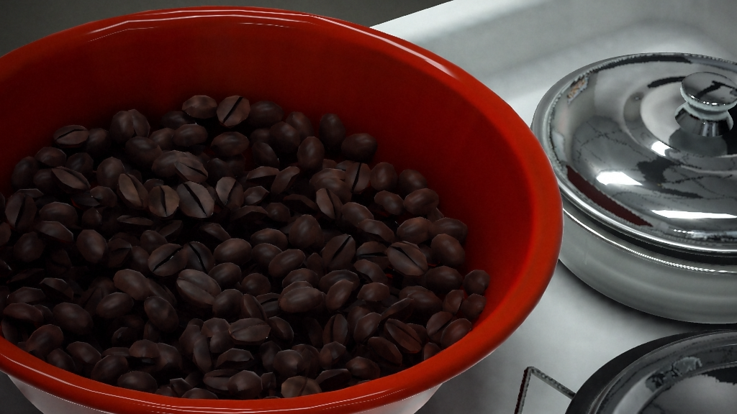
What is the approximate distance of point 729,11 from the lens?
0.647 metres

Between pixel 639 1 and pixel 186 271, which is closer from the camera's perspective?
pixel 186 271

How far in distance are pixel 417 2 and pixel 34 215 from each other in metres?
1.539

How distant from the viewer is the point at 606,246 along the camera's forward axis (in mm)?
541

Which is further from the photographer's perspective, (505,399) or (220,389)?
(505,399)

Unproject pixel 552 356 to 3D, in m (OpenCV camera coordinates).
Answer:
(0.049, 0.040, 0.533)

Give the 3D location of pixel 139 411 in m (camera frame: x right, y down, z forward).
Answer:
(-0.049, 0.044, 0.428)

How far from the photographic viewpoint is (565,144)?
555mm

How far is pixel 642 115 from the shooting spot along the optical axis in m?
0.560

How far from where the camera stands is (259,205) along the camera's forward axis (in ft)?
1.846

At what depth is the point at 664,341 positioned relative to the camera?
19.18 inches

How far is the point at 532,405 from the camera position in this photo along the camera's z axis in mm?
518

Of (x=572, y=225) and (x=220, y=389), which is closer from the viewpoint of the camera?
(x=220, y=389)

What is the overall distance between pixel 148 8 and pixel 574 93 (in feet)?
4.798

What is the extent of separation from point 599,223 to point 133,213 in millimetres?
136

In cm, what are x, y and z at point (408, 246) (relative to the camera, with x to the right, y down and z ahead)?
(1.0, 1.0, 51.8)

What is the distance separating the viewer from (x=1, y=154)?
1.713ft

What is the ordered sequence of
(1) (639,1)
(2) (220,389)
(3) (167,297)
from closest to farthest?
(2) (220,389) → (3) (167,297) → (1) (639,1)

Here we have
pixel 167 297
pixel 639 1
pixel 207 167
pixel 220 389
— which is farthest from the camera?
pixel 639 1

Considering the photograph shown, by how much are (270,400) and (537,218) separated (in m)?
0.094

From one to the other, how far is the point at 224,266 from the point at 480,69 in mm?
144

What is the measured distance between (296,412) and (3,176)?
13.3 centimetres

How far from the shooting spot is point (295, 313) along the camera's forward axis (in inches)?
20.83
